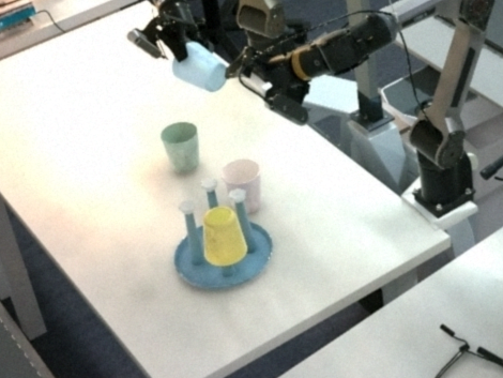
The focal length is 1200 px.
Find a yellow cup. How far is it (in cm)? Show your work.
Location: (220, 252)
Edges: (222, 206), (226, 265)
Size in pixels = sqrt((226 - 222)**2 + (265 - 206)**2) = 59 px
Actual size ~ 10.3 cm
Distance from the camera = focal length * actual size / size in pixels = 1200 * 10.3 / 59 = 209.5 cm
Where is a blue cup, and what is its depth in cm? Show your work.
Location: (200, 69)
Edges: (185, 58), (221, 87)
Size in pixels = sqrt((221 - 185)**2 + (87 - 58)**2) = 46 px
Actual size ~ 8.3 cm
Distance from the camera = focal length * actual size / size in pixels = 1200 * 8.3 / 46 = 216.5 cm
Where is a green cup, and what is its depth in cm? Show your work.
Location: (180, 149)
Edges: (179, 122), (179, 172)
Size in pixels = 172 - 122 = 50 px
Actual size ~ 10.2 cm
Distance from the camera = focal length * actual size / size in pixels = 1200 * 10.2 / 50 = 244.8 cm
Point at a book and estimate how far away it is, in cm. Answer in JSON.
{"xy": [2, 21], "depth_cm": 293.2}
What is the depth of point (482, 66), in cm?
251.5
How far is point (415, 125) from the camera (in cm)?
220.5
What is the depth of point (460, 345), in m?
1.988
